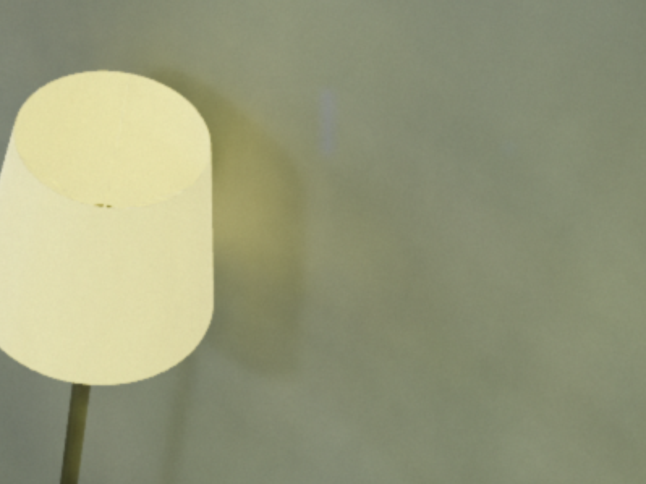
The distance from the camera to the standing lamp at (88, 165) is 2.45 m.
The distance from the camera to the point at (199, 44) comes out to 2.34 m.
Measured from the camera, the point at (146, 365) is 2.34 m away.
